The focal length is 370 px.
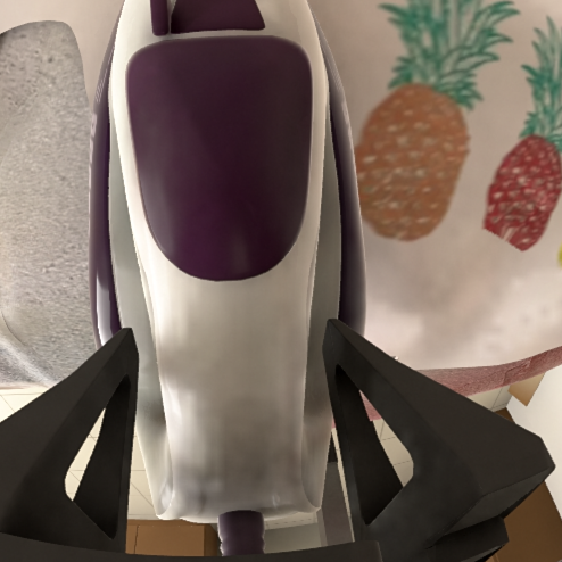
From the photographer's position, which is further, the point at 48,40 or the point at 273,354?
the point at 48,40

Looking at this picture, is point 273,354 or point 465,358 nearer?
point 273,354

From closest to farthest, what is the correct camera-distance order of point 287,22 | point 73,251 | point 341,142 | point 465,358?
1. point 287,22
2. point 341,142
3. point 73,251
4. point 465,358

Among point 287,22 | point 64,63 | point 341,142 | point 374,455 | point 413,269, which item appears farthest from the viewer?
point 413,269

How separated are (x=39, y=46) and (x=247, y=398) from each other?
198 mm

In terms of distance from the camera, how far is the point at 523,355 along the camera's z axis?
1.082ft

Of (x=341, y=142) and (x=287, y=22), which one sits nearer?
(x=287, y=22)

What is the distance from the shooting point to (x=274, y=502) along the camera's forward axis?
3.78 inches

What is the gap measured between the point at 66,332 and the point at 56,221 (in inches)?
3.52

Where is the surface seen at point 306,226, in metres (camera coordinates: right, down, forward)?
(0.005, -0.010, 0.067)

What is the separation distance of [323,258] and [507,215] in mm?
188

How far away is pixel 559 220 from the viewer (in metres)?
0.239

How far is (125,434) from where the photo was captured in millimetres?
91

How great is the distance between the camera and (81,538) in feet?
0.179

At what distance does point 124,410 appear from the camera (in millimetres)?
94

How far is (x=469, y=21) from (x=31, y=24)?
241 millimetres

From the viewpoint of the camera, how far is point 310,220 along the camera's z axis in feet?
0.220

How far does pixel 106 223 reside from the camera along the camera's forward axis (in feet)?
0.388

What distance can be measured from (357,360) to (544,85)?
23.6cm

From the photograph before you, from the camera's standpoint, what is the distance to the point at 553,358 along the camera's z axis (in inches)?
14.11

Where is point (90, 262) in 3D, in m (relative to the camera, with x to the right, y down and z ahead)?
(-0.075, -0.008, 0.132)

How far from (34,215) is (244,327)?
194 mm

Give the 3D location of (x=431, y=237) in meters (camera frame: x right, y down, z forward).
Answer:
(0.098, -0.028, 0.225)
